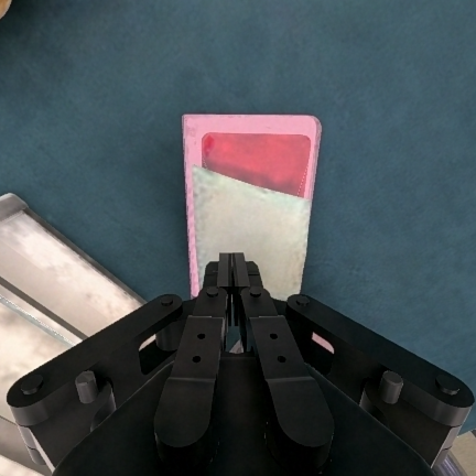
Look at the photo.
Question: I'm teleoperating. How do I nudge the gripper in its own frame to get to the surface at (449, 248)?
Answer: Right 17.1cm; down 1.4cm; forward 6.3cm.

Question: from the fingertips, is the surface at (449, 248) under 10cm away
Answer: Nope.

